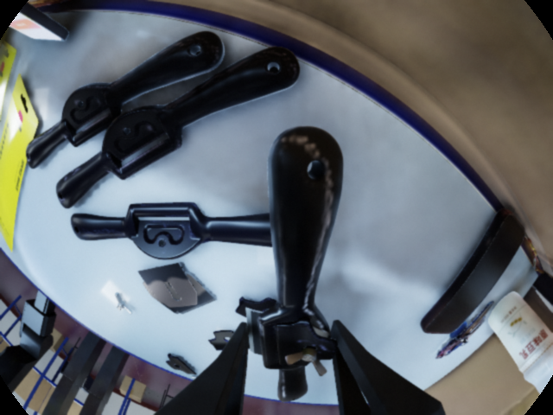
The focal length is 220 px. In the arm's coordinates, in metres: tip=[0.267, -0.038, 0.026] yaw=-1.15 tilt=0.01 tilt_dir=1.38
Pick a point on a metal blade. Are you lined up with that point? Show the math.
Metal blade: pixel (151, 274)
Where the gripper would land: (287, 275)
Gap right in the image ≈ -0.108 m
Gap up in the image ≈ -0.003 m
Image right, in the arm's axes = (cos(yaw), sin(yaw)) = (cos(-1.15), sin(-1.15)) = (0.408, -0.913)
Image up, in the arm's axes = (-sin(yaw), cos(yaw)) = (0.913, 0.408)
Move = gap right * image right + gap up * image up = -0.108 * (0.408, -0.913) + (-0.003) * (0.913, 0.408) = (-0.047, 0.097) m
Goal = tip + move = (0.267, -0.038) + (-0.047, 0.097) = (0.220, 0.059) m
Distance to move = sqrt((-0.047)^2 + 0.097^2) = 0.108 m
Lined up (within 0.02 m)? 0.108 >= 0.02, so no
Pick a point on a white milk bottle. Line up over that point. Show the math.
White milk bottle: pixel (501, 316)
Where the gripper would land: (287, 275)
Gap right in the image ≈ 0.311 m
Gap up in the image ≈ -0.102 m
Image right, in the arm's axes = (cos(yaw), sin(yaw)) = (cos(-1.15), sin(-1.15)) = (0.408, -0.913)
Image up, in the arm's axes = (-sin(yaw), cos(yaw)) = (0.913, 0.408)
Move = gap right * image right + gap up * image up = 0.311 * (0.408, -0.913) + (-0.102) * (0.913, 0.408) = (0.034, -0.326) m
Goal = tip + move = (0.267, -0.038) + (0.034, -0.326) = (0.301, -0.364) m
Distance to move = sqrt(0.034^2 + (-0.326)^2) = 0.328 m
Lined up already (within 0.02 m)? 0.328 >= 0.02, so no
